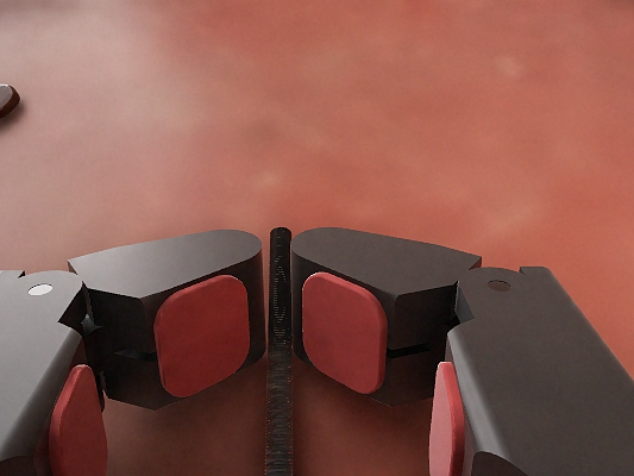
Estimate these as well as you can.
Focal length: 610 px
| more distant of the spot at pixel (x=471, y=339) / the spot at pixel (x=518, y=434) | spot at pixel (x=471, y=339) |
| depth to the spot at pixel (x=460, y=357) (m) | 0.134 |
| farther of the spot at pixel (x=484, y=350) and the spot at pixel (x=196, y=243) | spot at pixel (x=196, y=243) |
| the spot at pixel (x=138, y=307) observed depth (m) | 0.161 |
